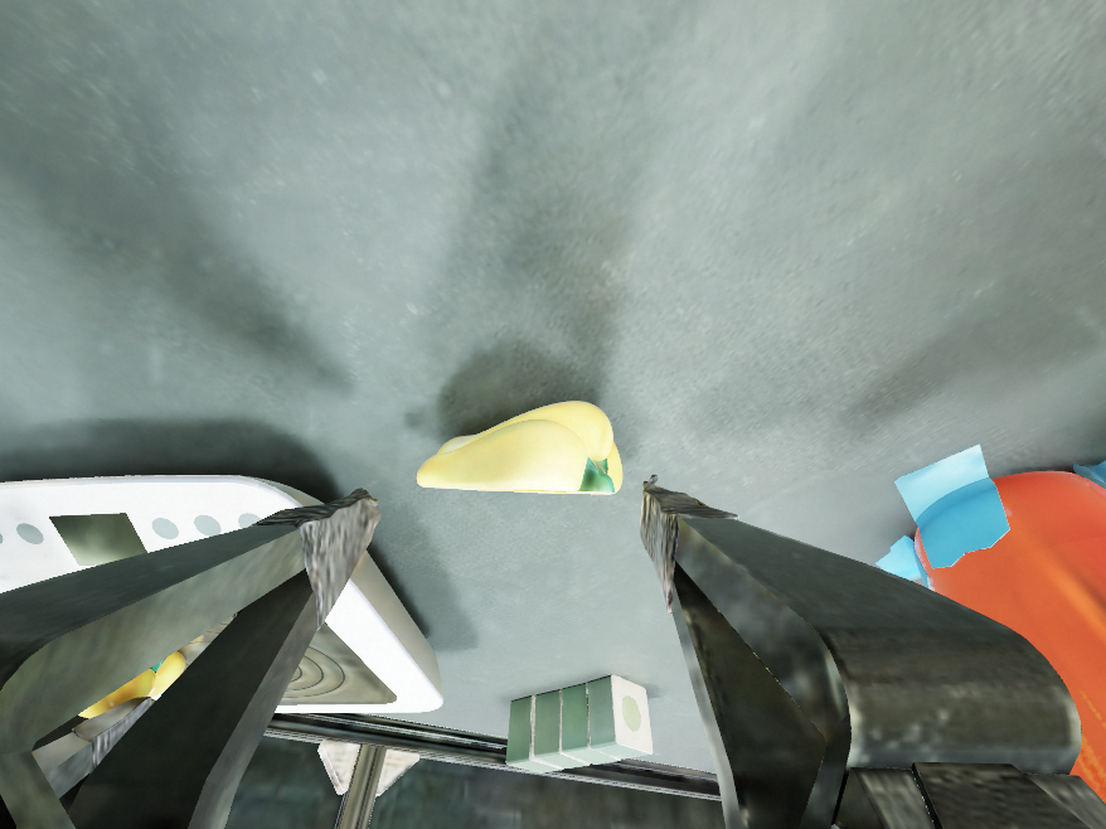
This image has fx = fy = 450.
<question>Estimate the physical length of the yellow bell pepper at (581, 442) from the picture. Give it in m.</question>
<answer>0.054</answer>
<question>Which is more close to camera, the green block at (620, 706) or the yellow bell pepper at (581, 442)?</question>
<answer>yellow bell pepper</answer>
